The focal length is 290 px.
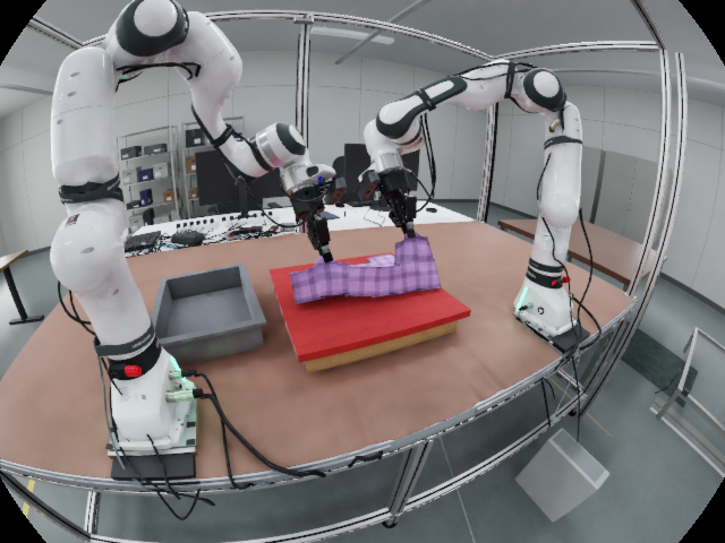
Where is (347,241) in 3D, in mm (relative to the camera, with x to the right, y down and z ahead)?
(-74, -144, 1376)

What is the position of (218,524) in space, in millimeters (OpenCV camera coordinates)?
(-563, 986, 707)

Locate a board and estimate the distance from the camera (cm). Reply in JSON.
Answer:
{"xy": [329, 329], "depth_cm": 60.9}

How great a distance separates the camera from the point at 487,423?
1.23m

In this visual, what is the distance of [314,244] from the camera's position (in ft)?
2.30

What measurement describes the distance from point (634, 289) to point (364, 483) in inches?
56.93

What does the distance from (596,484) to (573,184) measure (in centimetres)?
98.4

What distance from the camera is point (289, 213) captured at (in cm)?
192.8

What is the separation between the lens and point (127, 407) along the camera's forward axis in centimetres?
32.5

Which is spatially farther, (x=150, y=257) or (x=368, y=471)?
(x=150, y=257)

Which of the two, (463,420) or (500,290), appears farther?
(500,290)

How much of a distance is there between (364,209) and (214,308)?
1.46m

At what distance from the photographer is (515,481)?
90.6 centimetres

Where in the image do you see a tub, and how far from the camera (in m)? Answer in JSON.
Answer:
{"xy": [184, 328], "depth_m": 0.679}

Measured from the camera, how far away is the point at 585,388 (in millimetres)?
1117

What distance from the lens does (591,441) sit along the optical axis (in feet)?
3.25

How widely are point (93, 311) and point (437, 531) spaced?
124.7 centimetres

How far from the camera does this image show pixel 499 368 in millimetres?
596

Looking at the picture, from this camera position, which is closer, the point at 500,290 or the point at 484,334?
the point at 484,334
